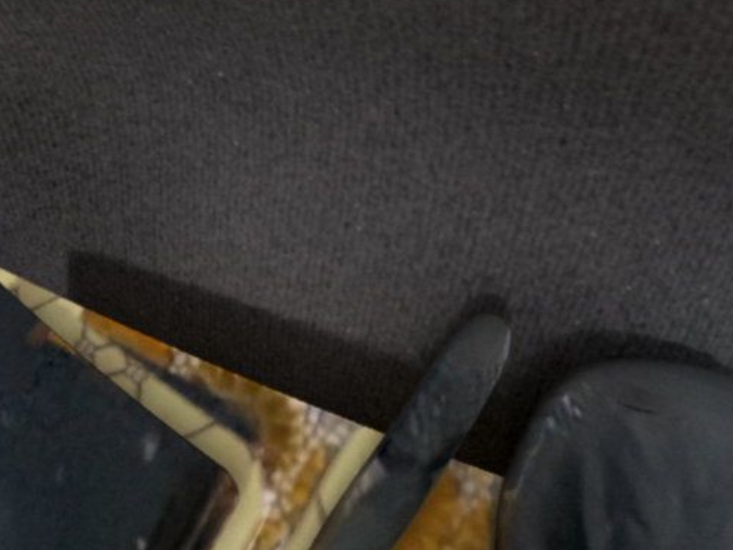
Input: Is the grey handled screwdriver at [474, 369] more remote from the camera than the surface at [540, 276]?
Output: no
Input: What distance separates the surface at [595, 255] from the camera? Tell me briefly.
Output: The depth at the surface at [595, 255] is 29.4 cm.
Input: How far does the camera sit from the surface at [644, 420]? Answer in a sentence.
Output: The surface at [644, 420] has a depth from the camera of 21.4 cm.
Input: Distance of the surface at [140, 438] from the lens? Answer in a sentence.
Output: Along the camera's viewing axis, the surface at [140, 438] is 21.7 cm out.
Input: Give me the direct distance from the surface at [595, 255] to the grey handled screwdriver at [474, 369]. Answer in a sentence.
Output: Measured in 3D, the distance from the surface at [595, 255] to the grey handled screwdriver at [474, 369] is 11.5 cm.
Input: distance from the surface at [494, 426] to the surface at [644, 420]? Answer in a sentence.
Output: The 3D distance between the surface at [494, 426] and the surface at [644, 420] comes to 15.1 cm.
